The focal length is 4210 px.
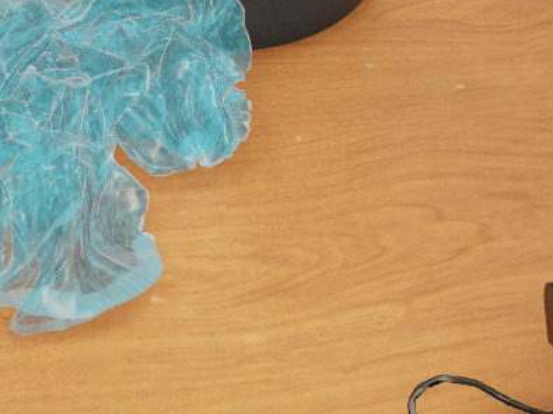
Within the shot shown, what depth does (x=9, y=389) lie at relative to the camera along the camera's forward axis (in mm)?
2261

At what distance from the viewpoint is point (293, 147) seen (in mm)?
2403

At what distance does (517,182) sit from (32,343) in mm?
303

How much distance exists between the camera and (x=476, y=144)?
7.914 ft

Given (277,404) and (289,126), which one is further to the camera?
(289,126)

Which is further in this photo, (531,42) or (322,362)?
(531,42)

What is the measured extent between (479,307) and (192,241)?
0.165 metres

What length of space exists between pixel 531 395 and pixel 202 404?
0.586 feet

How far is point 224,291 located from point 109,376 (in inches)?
3.57

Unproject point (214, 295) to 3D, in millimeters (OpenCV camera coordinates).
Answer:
(-34, 49, 2317)

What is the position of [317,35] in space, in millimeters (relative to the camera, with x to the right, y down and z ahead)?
(24, -101, 2470)

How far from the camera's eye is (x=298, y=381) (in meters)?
2.276

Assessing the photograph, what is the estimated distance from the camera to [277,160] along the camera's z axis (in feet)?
7.858

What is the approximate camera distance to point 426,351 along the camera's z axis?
2.296 metres

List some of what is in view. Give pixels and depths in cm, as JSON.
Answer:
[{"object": "blue plastic bag", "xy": [60, 259], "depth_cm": 226.2}]

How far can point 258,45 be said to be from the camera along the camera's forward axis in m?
2.453

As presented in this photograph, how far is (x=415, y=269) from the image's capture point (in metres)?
2.339
